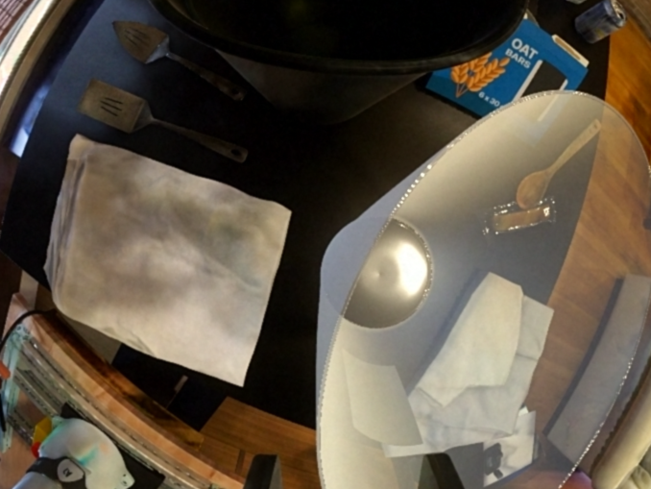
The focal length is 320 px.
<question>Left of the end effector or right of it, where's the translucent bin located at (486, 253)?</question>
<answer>right</answer>
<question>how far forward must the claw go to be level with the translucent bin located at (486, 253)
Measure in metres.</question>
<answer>0.233 m</answer>
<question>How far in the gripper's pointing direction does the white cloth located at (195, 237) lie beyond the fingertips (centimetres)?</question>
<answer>30.6 cm</answer>
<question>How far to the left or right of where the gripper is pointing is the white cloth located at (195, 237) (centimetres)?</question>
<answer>left: 17.7 cm</answer>
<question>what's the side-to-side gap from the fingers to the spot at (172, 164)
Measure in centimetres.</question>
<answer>left: 22.7 cm</answer>
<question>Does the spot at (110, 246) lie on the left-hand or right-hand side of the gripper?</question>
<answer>left</answer>
